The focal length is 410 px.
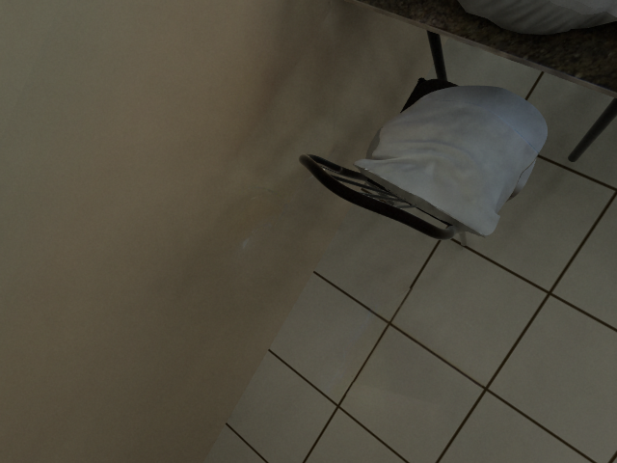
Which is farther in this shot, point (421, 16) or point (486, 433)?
point (486, 433)

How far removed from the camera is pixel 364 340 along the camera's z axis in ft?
5.534

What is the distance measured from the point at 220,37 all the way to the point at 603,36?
668 millimetres

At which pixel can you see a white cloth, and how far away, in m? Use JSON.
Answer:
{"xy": [415, 160], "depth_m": 0.856}

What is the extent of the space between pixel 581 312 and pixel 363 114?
100.7 centimetres

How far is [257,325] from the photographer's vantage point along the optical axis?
1.593 metres

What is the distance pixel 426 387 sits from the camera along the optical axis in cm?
158.0

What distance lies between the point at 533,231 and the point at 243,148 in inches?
44.16

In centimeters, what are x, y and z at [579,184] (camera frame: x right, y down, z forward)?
(95.3, -16.4, 144.1)

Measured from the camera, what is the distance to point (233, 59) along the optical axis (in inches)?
30.68

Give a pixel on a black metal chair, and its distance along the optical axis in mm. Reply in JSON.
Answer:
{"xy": [342, 192], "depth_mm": 711}

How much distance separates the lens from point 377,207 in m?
0.706

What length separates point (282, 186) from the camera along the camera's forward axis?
1187 millimetres

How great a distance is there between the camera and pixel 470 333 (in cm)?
153.6

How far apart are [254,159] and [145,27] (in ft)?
1.409

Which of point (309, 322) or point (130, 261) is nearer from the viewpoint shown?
point (130, 261)

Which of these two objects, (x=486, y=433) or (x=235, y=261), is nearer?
(x=235, y=261)

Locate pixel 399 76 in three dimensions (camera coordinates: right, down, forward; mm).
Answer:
(324, -551, 1460)

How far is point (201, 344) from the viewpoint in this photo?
1290 mm
